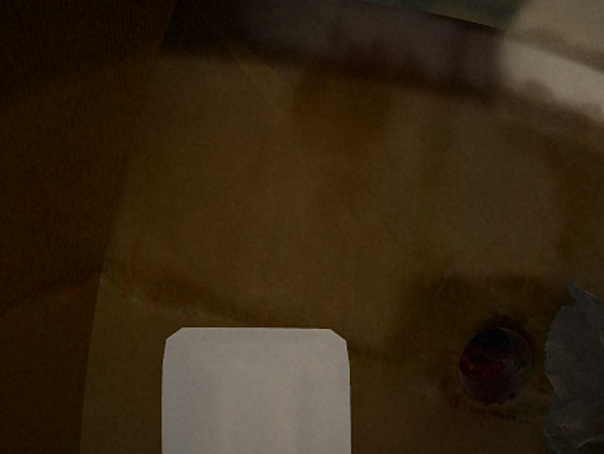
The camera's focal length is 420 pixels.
What distance separates the white plastic container at pixel (233, 427) from the camera in millimeters? Write numbers in words. eighty-one millimetres
Between the surface at (188, 392) and the surface at (561, 374), which is further from where the shot was taken? the surface at (561, 374)
Need to know if the surface at (569, 450) is further from the camera than the surface at (233, 447). Write 1 for yes and 0 for no. 1
Is it the surface at (219, 415) or the crumpled cloth at pixel (603, 397) that's farther from the camera? the crumpled cloth at pixel (603, 397)
If I'm looking through this camera, how far away is the surface at (582, 350) in millimeters? Write numbers in words. one hundred eighteen millimetres
What's the z-distance of the surface at (179, 388) from the camera in millimeters? Write numbers in words. eighty-eight millimetres
How far apart are the white plastic container at pixel (233, 427) and the surface at (188, 392) in real space, point to point in millimeters? Write numbers in words. thirteen millimetres
